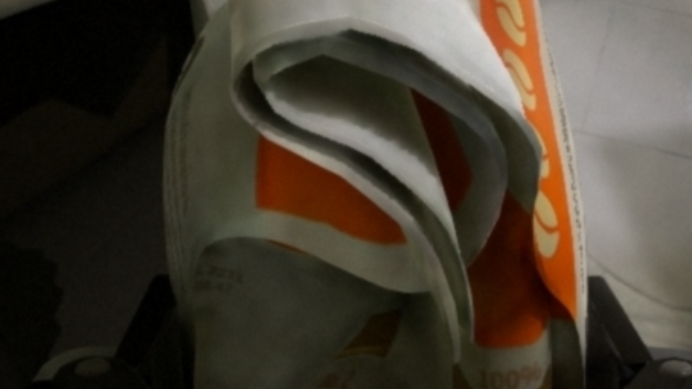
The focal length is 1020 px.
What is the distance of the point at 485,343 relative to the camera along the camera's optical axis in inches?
5.13

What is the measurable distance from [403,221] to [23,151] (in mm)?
177

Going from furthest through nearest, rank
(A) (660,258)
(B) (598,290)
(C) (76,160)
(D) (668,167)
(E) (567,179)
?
(D) (668,167) → (A) (660,258) → (C) (76,160) → (B) (598,290) → (E) (567,179)

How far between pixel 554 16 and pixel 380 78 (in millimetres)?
481

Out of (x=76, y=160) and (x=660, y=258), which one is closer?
(x=76, y=160)

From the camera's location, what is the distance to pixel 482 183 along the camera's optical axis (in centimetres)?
12.0

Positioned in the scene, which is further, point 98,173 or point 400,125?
point 98,173

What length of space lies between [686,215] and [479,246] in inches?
15.46

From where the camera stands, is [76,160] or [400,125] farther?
[76,160]

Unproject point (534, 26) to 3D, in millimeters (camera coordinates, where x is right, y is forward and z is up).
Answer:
(31, 166, 28)

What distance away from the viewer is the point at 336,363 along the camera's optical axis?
16.1 centimetres

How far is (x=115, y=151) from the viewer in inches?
10.88

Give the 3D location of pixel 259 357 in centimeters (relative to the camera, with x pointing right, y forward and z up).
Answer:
(-1.4, 16.4, -2.6)

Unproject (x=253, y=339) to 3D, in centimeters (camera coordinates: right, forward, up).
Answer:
(-1.5, 16.2, -2.3)

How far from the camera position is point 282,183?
15.1 cm

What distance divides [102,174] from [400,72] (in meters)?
0.194

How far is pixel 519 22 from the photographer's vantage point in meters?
0.158

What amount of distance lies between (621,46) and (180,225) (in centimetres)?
43.6

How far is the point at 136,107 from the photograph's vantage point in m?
0.270

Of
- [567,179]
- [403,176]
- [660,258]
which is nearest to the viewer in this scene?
[403,176]

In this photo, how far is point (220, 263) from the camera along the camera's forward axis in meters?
0.153

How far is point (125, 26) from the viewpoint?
251mm
